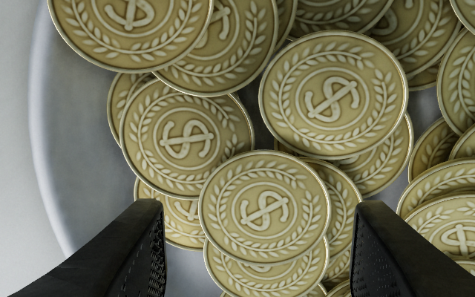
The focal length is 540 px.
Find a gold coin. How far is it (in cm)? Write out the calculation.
Pixel: (287, 203)
Edge pixels: (198, 207), (331, 207)
Apparent span = 331 - 198 = 133 px
Real span ≈ 3.4 cm
Depth = focal length · real span / apparent span = 540 · 3.4 / 133 = 13.8 cm
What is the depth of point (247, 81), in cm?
12.4
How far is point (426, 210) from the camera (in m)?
0.135
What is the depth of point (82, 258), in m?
0.091
